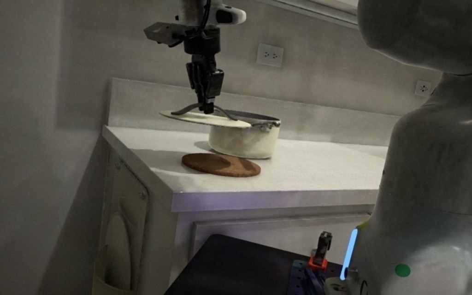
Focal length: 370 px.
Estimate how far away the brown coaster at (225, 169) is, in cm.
82.9
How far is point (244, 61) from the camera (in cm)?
139.9
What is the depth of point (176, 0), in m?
1.230
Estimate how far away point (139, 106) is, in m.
1.211
